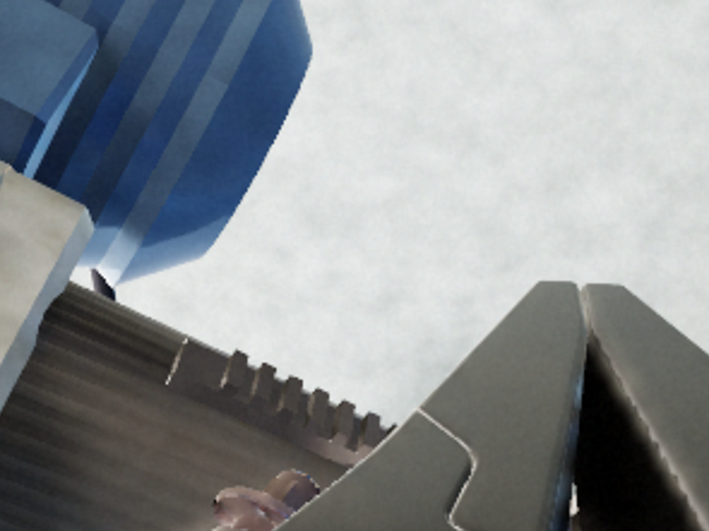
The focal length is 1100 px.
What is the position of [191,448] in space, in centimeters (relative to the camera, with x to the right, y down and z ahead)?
(-5.0, 5.7, 35.4)

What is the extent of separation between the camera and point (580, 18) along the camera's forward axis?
125.0cm

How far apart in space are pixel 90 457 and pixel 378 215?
1.075 m

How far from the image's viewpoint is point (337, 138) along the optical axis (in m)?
1.354

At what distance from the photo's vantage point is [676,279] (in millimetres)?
1428

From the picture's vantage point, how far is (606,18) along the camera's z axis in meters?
1.247

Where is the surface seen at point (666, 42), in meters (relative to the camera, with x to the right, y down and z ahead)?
(0.364, -0.262, 1.256)

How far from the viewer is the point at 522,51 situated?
127.7 cm

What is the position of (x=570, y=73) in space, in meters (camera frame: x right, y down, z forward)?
(0.256, -0.228, 1.286)

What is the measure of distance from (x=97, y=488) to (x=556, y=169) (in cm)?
107.7

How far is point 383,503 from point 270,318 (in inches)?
56.95

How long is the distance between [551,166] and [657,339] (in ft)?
4.233

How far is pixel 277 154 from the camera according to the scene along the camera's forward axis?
137.2 centimetres

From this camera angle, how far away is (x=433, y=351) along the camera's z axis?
1517 millimetres

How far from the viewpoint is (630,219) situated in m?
1.384

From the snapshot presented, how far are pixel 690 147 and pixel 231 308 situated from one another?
0.634 meters

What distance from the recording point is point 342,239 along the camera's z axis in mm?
1430

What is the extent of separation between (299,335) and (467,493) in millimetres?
1457
